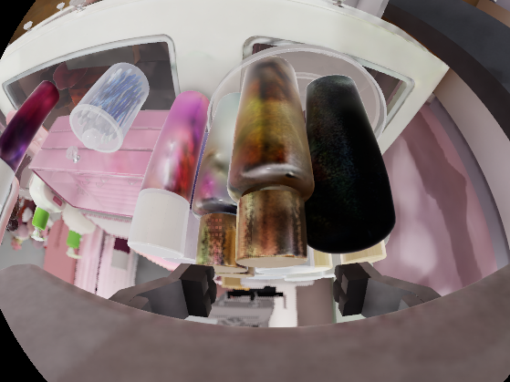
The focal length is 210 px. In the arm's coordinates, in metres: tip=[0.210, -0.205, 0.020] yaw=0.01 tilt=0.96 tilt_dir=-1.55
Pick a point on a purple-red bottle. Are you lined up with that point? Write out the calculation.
Purple-red bottle: at (57, 96)
Going straight down, the gripper lands at: (274, 257)
Gap right in the picture ≈ -0.312 m
Gap up in the picture ≈ 0.023 m
Picture right, in the arm's axes = (cos(yaw), sin(yaw)) = (cos(0.01), sin(0.01)) = (1.000, 0.010)
Picture up, in the arm's axes = (-sin(yaw), cos(yaw)) = (-0.010, 1.000)
Move = gap right · picture right + gap up · picture up = -0.312 · (1.000, 0.010) + 0.023 · (-0.010, 1.000) = (-0.312, 0.020) m
Target = tip + move = (0.210, -0.205) + (-0.312, 0.020) = (-0.102, -0.185) m
Distance to move = √((-0.312)² + 0.020²) = 0.313 m
Lined up (within 0.02 m)? 0.313 ≥ 0.02, so no
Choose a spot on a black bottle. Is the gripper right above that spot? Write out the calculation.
Black bottle: at (356, 147)
Going straight down, the gripper lands at: (274, 257)
Gap right in the picture ≈ 0.064 m
Gap up in the picture ≈ -0.019 m (as if seen from straight overhead; perspective puts the point's pixel above the landing spot)
Picture right, in the arm's axes = (cos(yaw), sin(yaw)) = (cos(0.01), sin(0.01)) = (1.000, 0.010)
Picture up, in the arm's axes = (-sin(yaw), cos(yaw)) = (-0.010, 1.000)
Move = gap right · picture right + gap up · picture up = 0.064 · (1.000, 0.010) + (-0.019) · (-0.010, 1.000) = (0.064, -0.018) m
Target = tip + move = (0.210, -0.205) + (0.064, -0.018) = (0.274, -0.223) m
Distance to move = √(0.064² + (-0.018)²) = 0.066 m
Lined up (within 0.02 m)? 0.066 ≥ 0.02, so no
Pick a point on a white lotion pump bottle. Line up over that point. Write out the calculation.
White lotion pump bottle: at (48, 202)
Going straight down, the gripper lands at: (274, 257)
Gap right in the picture ≈ -0.380 m
Gap up in the picture ≈ -0.091 m (as if seen from straight overhead; perspective puts the point's pixel above the landing spot)
Picture right, in the arm's axes = (cos(yaw), sin(yaw)) = (cos(0.01), sin(0.01)) = (1.000, 0.010)
Picture up, in the arm's axes = (-sin(yaw), cos(yaw)) = (-0.010, 1.000)
Move = gap right · picture right + gap up · picture up = -0.380 · (1.000, 0.010) + (-0.091) · (-0.010, 1.000) = (-0.379, -0.095) m
Target = tip + move = (0.210, -0.205) + (-0.379, -0.095) = (-0.169, -0.300) m
Distance to move = √((-0.379)² + (-0.095)²) = 0.391 m
Lined up to begin with (within 0.02 m)? 0.391 ≥ 0.02, so no
